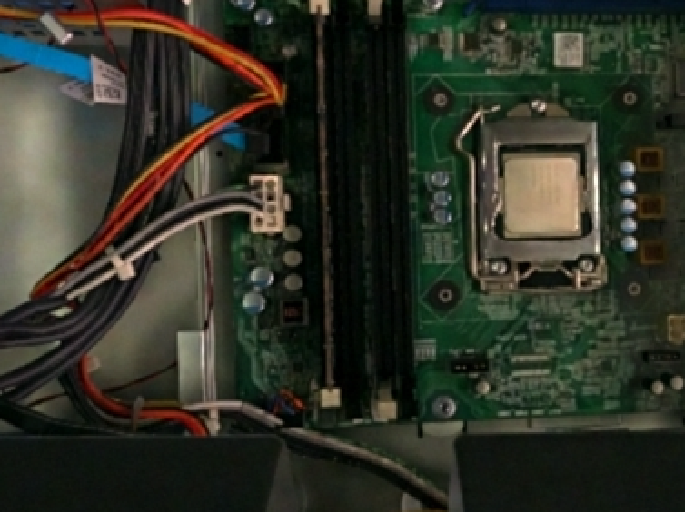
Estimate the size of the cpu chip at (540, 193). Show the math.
Real size: about 3.6 cm
Endpoints: (539, 147), (543, 241)
Size in pixels = sqrt((543 - 539)^2 + (241 - 147)^2) = 94 px
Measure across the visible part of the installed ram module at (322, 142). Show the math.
Real size: about 13.3 cm
Endpoints: (319, 5), (330, 391)
Size in pixels = sqrt((330 - 319)^2 + (391 - 5)^2) = 386 px
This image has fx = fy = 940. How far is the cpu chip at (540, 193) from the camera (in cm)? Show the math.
Distance = focal length * real size / size in pixels = 940 * 3.6 / 94 = 36.0 cm
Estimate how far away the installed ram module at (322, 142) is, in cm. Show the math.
Distance = focal length * real size / size in pixels = 940 * 13.3 / 386 = 32.4 cm
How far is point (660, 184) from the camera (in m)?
0.371
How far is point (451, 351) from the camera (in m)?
0.363
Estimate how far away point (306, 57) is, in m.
0.355
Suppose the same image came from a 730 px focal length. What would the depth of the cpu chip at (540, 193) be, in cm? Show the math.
Distance = focal length * real size / size in pixels = 730 * 3.6 / 94 = 28.0 cm
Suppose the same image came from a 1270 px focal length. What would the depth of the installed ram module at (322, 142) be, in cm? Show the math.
Distance = focal length * real size / size in pixels = 1270 * 13.3 / 386 = 43.8 cm
